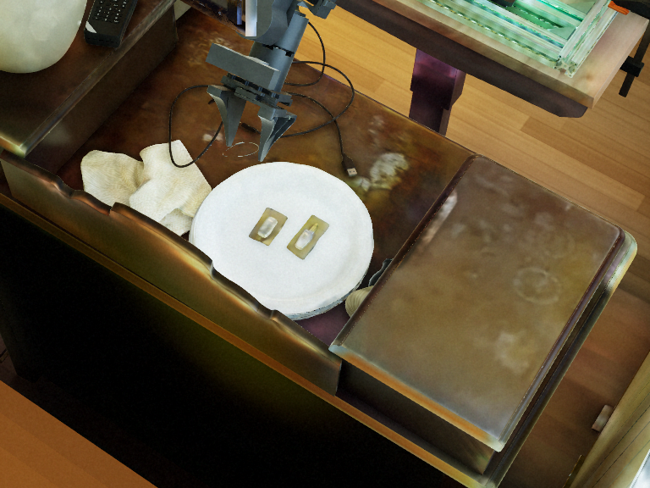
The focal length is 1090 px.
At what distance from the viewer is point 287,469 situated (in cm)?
182.9

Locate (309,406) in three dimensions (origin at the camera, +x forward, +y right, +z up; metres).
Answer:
(1.572, -0.023, -0.234)

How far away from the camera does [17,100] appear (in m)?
1.542

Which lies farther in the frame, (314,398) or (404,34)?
(404,34)

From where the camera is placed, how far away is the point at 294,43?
1.424 meters

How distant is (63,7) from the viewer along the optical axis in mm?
1452

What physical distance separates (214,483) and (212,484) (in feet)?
0.054

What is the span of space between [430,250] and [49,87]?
0.593m

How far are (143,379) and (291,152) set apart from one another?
0.521 meters

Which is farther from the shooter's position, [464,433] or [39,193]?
[39,193]

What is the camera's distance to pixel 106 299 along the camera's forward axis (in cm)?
172.8

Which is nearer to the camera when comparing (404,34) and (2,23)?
(2,23)

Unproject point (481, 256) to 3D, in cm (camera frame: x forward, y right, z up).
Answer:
(144.6, 20.7, -1.6)

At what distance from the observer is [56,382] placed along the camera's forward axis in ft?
7.395

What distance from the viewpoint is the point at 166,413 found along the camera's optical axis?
1.980 m

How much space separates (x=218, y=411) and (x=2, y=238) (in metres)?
0.458

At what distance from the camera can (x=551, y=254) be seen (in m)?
1.453
